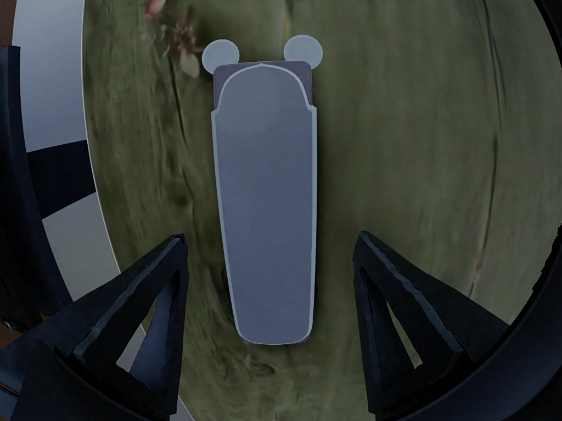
distance from fingertips to the grey-purple elongated slab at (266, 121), in m?
Around 0.05 metres
distance from fingertips to the surface at (138, 159), in m?
Around 0.09 metres
distance from fingertips to the surface at (530, 276), in m?
Around 0.23 metres
distance from fingertips to the surface at (349, 246), in m?
Around 0.06 metres
